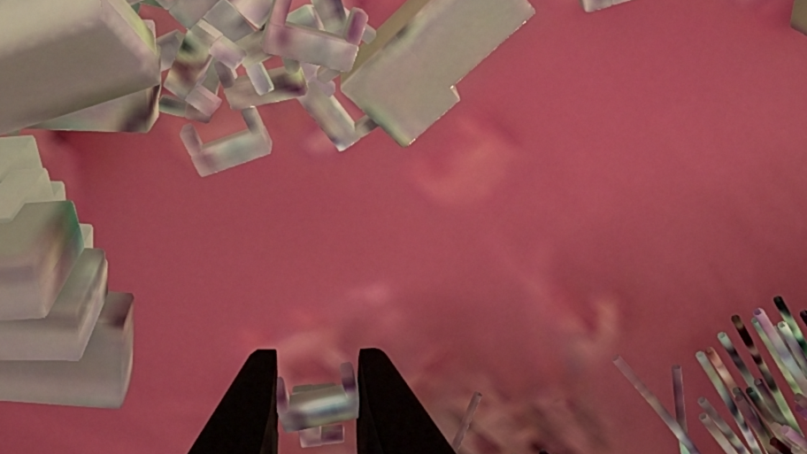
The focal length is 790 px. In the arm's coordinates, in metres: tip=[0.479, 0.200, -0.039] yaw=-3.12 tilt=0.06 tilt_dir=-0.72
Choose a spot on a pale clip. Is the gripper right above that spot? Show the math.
Pale clip: at (334, 46)
Going straight down, the gripper lands at: (322, 290)
Error right in the picture ≈ 0.001 m
Error up in the picture ≈ 0.045 m
Picture right, in the arm's axes = (cos(yaw), sin(yaw)) = (cos(-3.12), sin(-3.12)) = (-1.000, -0.022)
Picture up, in the arm's axes = (-sin(yaw), cos(yaw)) = (0.022, -1.000)
Move = error right · picture right + error up · picture up = 0.001 · (-1.000, -0.022) + 0.045 · (0.022, -1.000) = (0.000, -0.045) m
New position = tip + move = (0.479, 0.200) + (0.000, -0.045) = (0.479, 0.155) m
Length of the move = √(0.000² + (-0.045)²) = 0.045 m
Lined up (within 0.02 m)? 0.045 ≥ 0.02, so no
